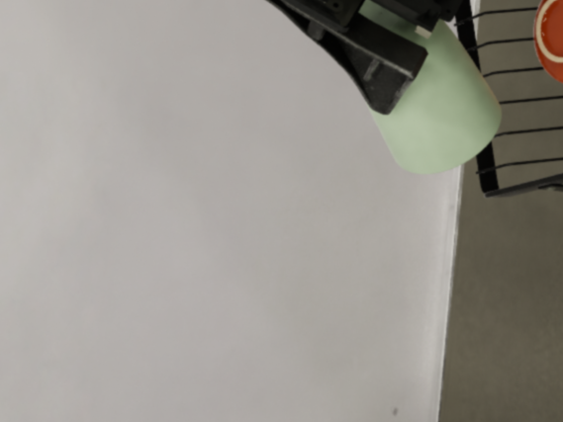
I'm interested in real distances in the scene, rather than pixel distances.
<question>What is the distance between the spot at (486, 31) and the spot at (465, 177), measured point to point? Answer in a sentence.</question>
<answer>The direct distance between the spot at (486, 31) and the spot at (465, 177) works out to 15 centimeters.</answer>
<question>What is the distance between the spot at (519, 81) and the spot at (508, 53), measured point to point? Answer in a sentence.</question>
<answer>The direct distance between the spot at (519, 81) and the spot at (508, 53) works out to 3 centimeters.</answer>
<question>What is the distance between the spot at (526, 19) and the spot at (469, 23), measured point to point? Answer in a sentence.</question>
<answer>The direct distance between the spot at (526, 19) and the spot at (469, 23) works out to 29 centimeters.</answer>
<question>Does the spot at (542, 11) sit beyond the 37 centimeters mark from the camera? (Y/N)</question>
<answer>Y.</answer>
